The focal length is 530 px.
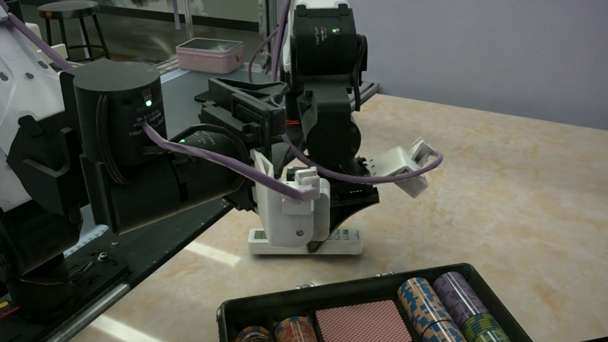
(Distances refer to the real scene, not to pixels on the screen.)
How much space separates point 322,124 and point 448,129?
590 millimetres

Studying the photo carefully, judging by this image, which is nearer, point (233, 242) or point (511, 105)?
point (233, 242)

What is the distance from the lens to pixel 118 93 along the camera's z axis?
342 millimetres

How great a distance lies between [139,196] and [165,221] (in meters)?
0.41

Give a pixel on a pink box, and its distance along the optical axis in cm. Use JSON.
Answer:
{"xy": [232, 54], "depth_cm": 139.0}

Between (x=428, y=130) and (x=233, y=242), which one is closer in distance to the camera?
(x=233, y=242)

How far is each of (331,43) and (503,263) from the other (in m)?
0.36

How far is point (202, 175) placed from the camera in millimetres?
414

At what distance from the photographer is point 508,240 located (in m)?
0.73

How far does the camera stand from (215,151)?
1.386ft

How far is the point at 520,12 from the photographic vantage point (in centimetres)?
109.3

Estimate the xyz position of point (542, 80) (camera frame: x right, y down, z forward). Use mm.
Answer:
(502, -191, 1127)

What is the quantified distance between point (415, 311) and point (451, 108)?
2.285 feet

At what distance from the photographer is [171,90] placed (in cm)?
128.6

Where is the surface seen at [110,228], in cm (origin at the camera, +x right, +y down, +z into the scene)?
(-14.3, 4.3, 39.5)

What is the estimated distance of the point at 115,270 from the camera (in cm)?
66.1

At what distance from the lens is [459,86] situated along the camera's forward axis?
121.4 centimetres

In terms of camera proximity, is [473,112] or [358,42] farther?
[473,112]
